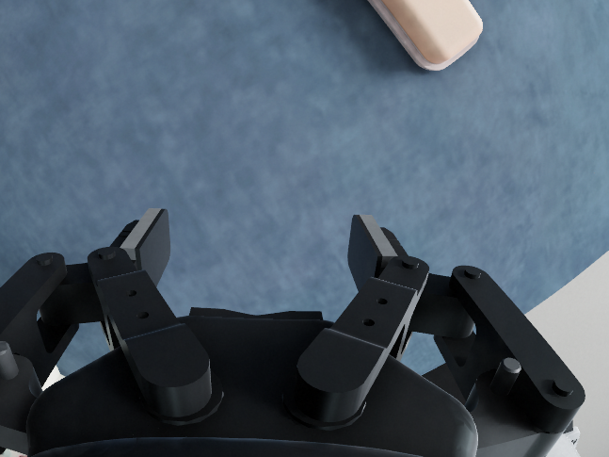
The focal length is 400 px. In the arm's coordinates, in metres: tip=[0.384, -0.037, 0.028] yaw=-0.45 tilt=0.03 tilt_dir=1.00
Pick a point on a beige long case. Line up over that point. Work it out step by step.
Beige long case: at (424, 5)
Where the gripper would land: (261, 175)
Error right in the image ≈ 0.085 m
Error up in the image ≈ 0.105 m
Image right, in the arm's axes = (cos(yaw), sin(yaw)) = (cos(-0.45), sin(-0.45)) = (0.900, -0.435)
Image up, in the arm's axes = (-sin(yaw), cos(yaw)) = (0.435, 0.900)
Move = error right * image right + error up * image up = 0.085 * (0.900, -0.435) + 0.105 * (0.435, 0.900) = (0.122, 0.058) m
Target = tip + move = (0.384, -0.037) + (0.122, 0.058) = (0.506, 0.021) m
Length of the move = sqrt(0.122^2 + 0.058^2) = 0.135 m
Lined up before the move (within 0.02 m)? 0.135 >= 0.02, so no
